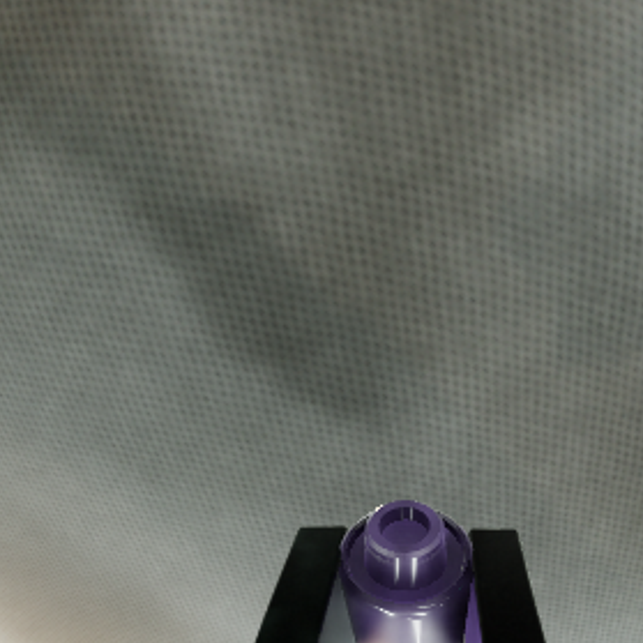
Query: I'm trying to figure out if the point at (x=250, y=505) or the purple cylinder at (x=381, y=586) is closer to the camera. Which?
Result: The purple cylinder at (x=381, y=586)
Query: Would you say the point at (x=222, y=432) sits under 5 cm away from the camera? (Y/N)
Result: N
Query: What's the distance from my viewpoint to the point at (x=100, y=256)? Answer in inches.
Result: 3.8 in
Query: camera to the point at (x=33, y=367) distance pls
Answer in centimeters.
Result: 10.7 cm
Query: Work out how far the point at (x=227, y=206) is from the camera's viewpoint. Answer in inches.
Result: 3.5 in
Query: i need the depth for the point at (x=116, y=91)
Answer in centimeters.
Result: 8.3 cm
